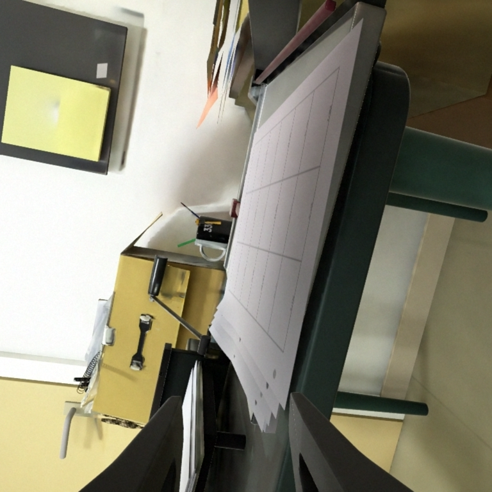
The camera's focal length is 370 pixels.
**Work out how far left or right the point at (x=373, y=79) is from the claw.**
right 11.2cm

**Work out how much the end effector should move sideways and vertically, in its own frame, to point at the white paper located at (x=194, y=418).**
left 5.1cm, down 29.0cm

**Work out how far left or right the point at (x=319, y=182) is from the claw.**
right 5.1cm

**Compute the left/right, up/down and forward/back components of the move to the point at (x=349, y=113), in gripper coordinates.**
right 8.6cm, up 8.1cm, forward 19.5cm

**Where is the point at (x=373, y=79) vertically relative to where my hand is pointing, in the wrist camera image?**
up 10.6cm

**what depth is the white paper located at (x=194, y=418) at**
47.6cm

